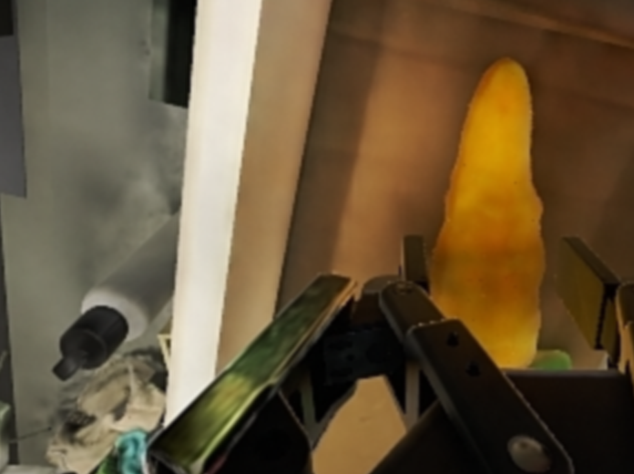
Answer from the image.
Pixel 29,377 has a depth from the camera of 38.4 inches.
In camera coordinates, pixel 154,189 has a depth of 29.3 inches.
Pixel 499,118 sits 5.2 inches from the camera.
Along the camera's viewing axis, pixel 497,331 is 6.0 inches out.
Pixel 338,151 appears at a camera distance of 6.6 inches.
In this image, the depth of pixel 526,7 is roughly 5.0 inches.
